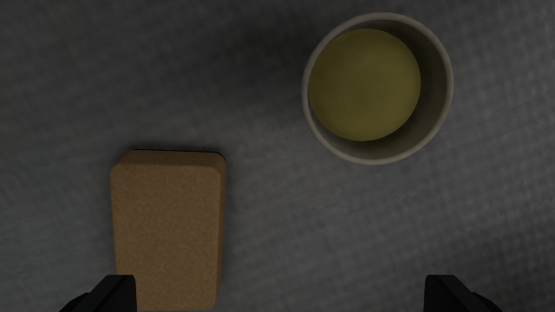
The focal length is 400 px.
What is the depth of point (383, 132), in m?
0.209
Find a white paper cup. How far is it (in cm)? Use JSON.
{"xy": [405, 29], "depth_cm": 19.3}
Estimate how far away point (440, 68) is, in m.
0.194
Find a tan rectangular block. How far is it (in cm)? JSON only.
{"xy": [179, 263], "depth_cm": 27.0}
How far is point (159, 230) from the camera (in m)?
0.263
